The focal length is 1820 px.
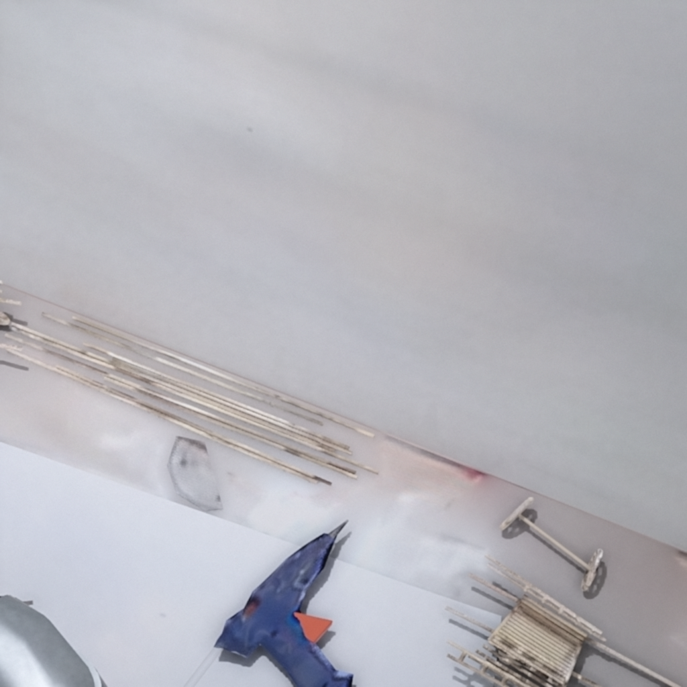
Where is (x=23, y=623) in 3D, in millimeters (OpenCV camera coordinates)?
(-194, 170, 1104)

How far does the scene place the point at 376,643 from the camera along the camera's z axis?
1.46 metres

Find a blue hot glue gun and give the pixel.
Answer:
(294, 639)

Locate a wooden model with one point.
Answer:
(509, 657)

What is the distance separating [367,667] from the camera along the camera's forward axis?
1450mm

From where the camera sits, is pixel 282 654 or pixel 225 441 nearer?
pixel 282 654

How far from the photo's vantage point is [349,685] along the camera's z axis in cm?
141.8

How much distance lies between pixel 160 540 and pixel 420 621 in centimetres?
22.3

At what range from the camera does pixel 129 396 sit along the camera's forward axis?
154.4 centimetres

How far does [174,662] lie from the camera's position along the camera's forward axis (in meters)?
1.44

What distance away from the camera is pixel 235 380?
156.1 cm

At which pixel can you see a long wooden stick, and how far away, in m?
[276,418], 1.547 m

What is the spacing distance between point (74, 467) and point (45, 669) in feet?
1.43

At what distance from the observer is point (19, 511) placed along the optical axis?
4.874ft

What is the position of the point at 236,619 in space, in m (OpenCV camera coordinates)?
(-0.085, 0.219, 1.439)

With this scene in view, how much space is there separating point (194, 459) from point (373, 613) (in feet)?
0.65

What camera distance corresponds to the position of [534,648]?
56.89 inches

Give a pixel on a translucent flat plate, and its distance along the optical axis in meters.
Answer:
(197, 480), 1.514 meters

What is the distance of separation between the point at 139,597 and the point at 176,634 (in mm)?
43
